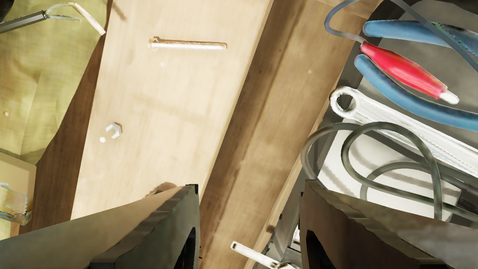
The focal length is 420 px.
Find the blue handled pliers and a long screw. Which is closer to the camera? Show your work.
Blue handled pliers: pixel (390, 87), depth ≈ 23.0 cm
Long screw: pixel (216, 46), depth ≈ 26.4 cm
Depths: 23.0 < 26.4
Closer: blue handled pliers
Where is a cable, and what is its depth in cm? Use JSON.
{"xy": [450, 174], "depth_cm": 24.4}
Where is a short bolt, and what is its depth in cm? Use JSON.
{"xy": [114, 133], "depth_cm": 30.0}
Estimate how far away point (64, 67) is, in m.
0.311
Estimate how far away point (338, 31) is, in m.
0.232
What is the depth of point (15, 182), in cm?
32.4
